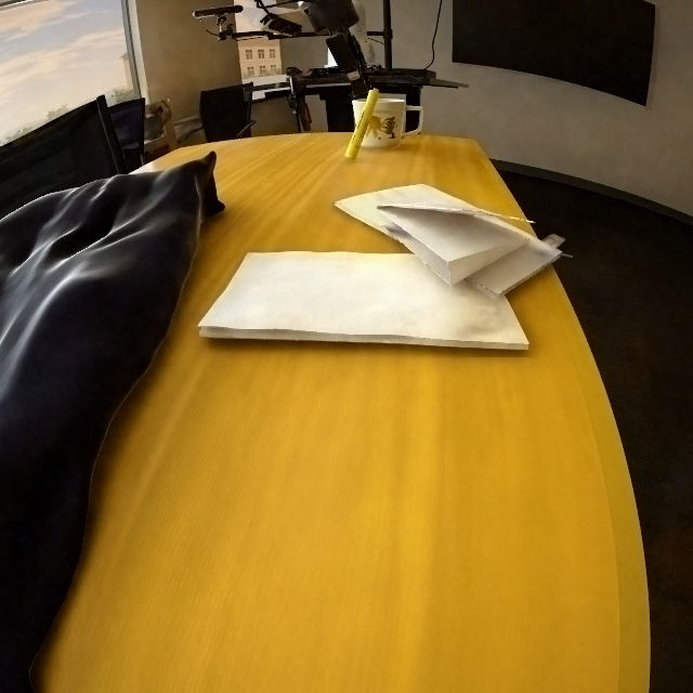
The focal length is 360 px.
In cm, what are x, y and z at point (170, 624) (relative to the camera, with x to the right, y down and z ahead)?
(-6.6, 10.5, 9.6)

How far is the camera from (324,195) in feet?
1.284

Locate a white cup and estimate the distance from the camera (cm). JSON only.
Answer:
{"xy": [390, 115], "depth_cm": 52.0}

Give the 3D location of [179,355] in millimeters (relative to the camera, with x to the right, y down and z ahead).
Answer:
(-102, 6, 204)

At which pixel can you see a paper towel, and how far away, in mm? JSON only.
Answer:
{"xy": [447, 237], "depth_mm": 233}

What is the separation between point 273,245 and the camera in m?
0.301

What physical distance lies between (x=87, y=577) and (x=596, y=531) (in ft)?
0.720

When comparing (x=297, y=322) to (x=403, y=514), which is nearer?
(x=403, y=514)

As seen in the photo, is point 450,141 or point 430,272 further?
point 450,141

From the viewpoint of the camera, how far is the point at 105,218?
0.870 ft

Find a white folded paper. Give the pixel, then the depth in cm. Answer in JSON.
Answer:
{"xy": [442, 316], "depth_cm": 20.8}

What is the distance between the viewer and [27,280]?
19.0cm

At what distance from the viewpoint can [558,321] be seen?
21.3cm

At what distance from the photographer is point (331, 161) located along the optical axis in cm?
51.3

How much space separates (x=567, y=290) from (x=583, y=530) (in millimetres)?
1729

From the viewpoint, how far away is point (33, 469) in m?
0.108

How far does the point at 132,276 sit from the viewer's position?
0.642 ft

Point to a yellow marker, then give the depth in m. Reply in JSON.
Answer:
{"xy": [361, 122], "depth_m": 0.476}

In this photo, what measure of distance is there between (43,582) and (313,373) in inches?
6.70

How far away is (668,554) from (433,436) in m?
1.117

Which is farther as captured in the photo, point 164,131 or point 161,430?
point 164,131
